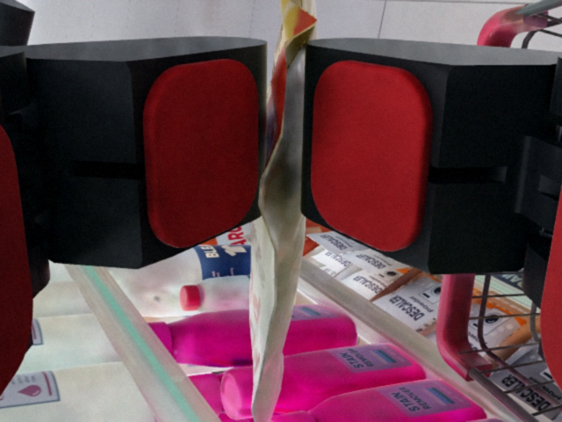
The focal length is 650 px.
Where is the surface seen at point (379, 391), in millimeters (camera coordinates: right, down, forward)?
(96, 176, 635)

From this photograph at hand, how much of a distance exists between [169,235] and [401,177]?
1.71 inches

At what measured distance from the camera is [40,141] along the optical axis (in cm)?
11.0

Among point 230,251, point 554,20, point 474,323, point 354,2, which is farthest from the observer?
point 354,2

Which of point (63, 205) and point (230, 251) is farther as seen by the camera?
point (230, 251)

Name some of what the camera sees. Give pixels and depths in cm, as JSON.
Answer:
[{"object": "shopping cart", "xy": [461, 351], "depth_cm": 61.3}]

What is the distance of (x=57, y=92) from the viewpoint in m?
0.11

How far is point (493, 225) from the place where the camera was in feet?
0.39

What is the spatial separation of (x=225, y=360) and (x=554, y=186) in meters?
0.65

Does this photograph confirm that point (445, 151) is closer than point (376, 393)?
Yes

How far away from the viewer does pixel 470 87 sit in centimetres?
10.9

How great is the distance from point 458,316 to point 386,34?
1360 mm

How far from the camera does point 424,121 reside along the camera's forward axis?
0.11 meters

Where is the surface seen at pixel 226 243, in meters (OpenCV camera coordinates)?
(-0.092, 0.055, 1.105)

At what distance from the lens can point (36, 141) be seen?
4.29 inches

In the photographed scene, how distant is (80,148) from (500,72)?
0.238 feet

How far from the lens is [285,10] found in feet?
0.49

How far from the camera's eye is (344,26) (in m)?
2.01
